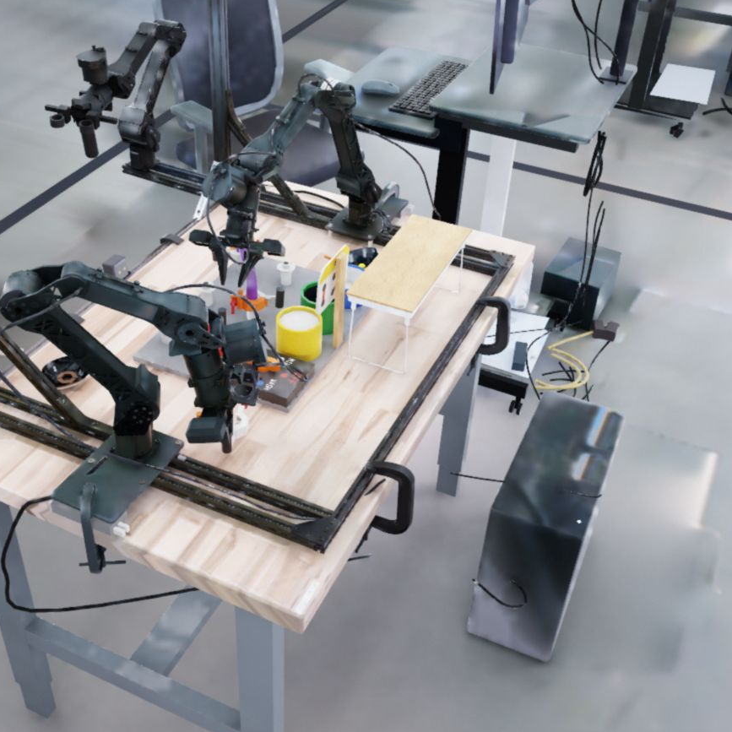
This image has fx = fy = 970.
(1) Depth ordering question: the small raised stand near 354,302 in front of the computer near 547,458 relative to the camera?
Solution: yes
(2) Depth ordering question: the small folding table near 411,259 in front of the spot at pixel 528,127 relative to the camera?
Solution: yes
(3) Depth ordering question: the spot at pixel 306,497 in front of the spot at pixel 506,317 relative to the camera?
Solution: yes
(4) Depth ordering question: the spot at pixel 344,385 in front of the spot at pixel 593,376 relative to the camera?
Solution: yes
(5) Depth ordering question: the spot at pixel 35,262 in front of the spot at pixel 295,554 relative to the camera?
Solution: no
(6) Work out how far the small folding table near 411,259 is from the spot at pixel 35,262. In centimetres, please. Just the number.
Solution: 217
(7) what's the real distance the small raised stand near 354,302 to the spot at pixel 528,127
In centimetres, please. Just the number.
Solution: 95
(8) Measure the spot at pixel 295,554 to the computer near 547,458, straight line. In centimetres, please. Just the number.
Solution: 93
